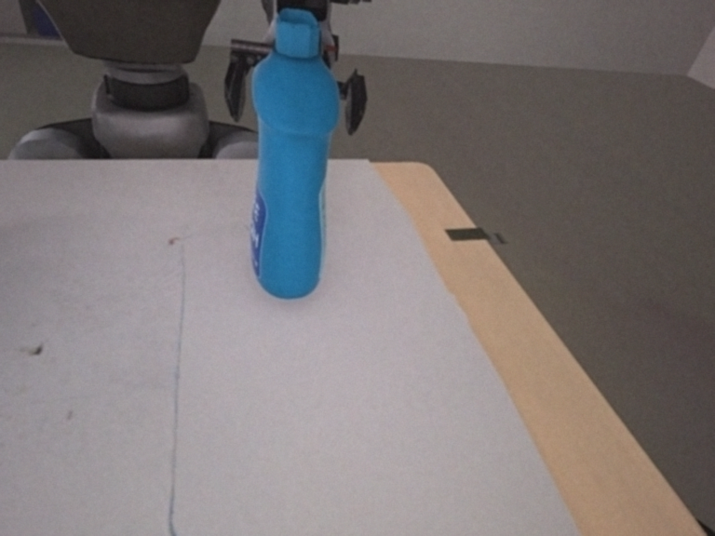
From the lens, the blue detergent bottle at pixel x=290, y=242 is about 0.333 metres away.
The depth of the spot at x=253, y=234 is 0.360 metres.
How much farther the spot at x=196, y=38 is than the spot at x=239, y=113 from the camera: 0.146 metres.
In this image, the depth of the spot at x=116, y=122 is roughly 0.562 metres.
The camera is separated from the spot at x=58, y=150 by 0.561 metres.
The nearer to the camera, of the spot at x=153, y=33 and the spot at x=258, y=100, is the spot at x=258, y=100.
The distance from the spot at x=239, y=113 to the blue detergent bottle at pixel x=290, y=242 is 0.117 metres.
